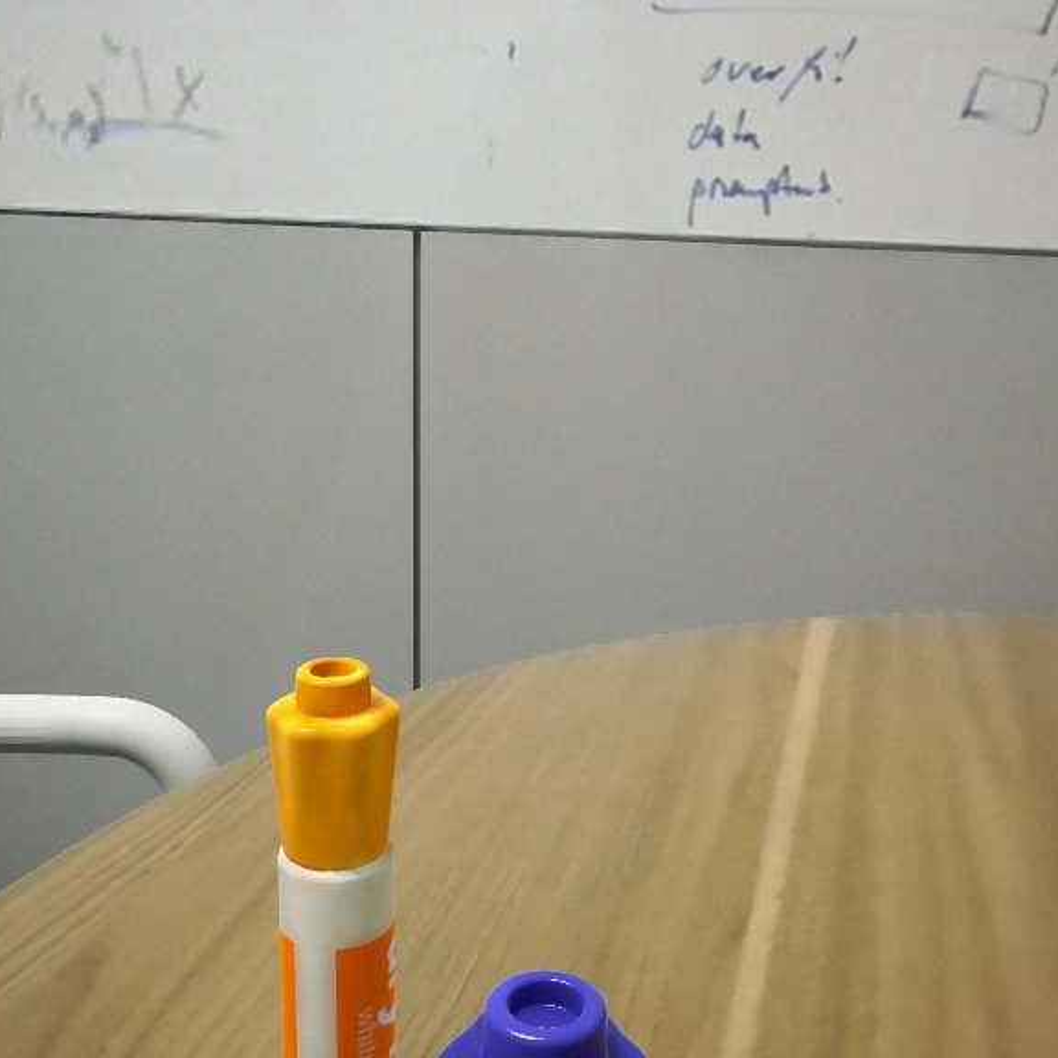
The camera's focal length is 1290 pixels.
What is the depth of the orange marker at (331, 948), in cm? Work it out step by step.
Real span ≈ 1.7 cm
Edge pixels: (279, 948), (394, 948)
Apparent span = 394 - 279 = 115 px
Distance from the camera = focal length × real span / apparent span = 1290 × 1.7 / 115 = 19.1 cm
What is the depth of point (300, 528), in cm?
123.3
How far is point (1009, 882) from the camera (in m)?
0.422
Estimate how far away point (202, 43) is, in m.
1.148
